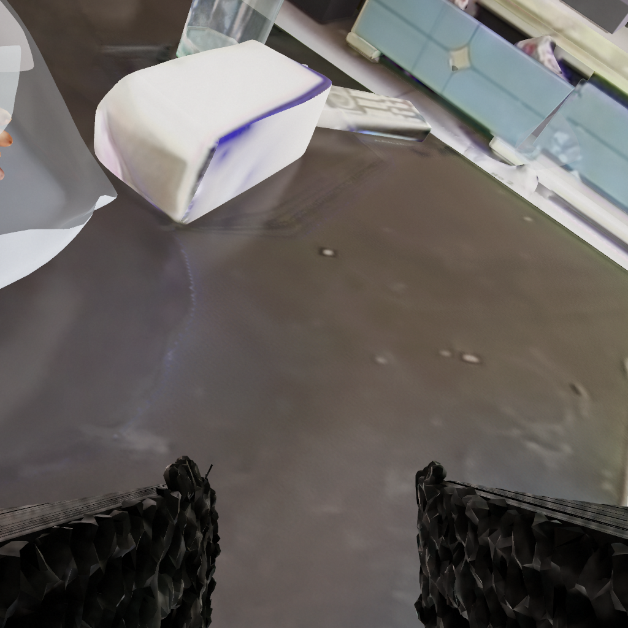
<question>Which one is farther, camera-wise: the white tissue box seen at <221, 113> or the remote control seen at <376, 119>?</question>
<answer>remote control</answer>
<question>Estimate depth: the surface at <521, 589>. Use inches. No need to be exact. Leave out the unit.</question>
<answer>2</answer>
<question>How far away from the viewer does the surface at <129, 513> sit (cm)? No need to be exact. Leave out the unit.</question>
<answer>6</answer>
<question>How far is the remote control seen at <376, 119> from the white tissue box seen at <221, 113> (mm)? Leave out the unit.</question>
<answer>237</answer>
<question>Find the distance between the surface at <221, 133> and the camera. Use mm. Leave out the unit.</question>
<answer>367</answer>
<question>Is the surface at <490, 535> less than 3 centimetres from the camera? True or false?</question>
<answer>false</answer>
